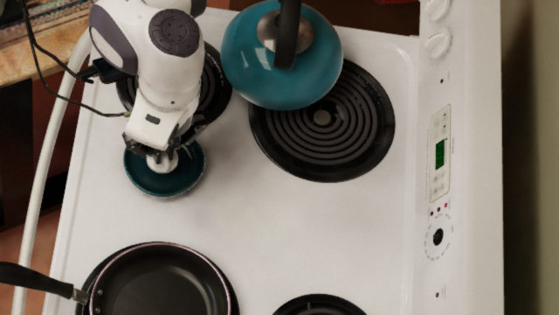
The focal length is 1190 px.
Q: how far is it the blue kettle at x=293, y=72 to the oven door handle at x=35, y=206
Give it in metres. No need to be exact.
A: About 0.5 m.
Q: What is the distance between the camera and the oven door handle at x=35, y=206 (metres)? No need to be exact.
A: About 1.9 m.
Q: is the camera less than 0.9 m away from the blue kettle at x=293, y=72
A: No.
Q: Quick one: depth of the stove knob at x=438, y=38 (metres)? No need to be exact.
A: About 1.9 m.
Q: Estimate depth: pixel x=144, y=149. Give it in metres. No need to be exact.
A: About 1.8 m.
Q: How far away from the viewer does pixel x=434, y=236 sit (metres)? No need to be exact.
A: About 1.7 m.
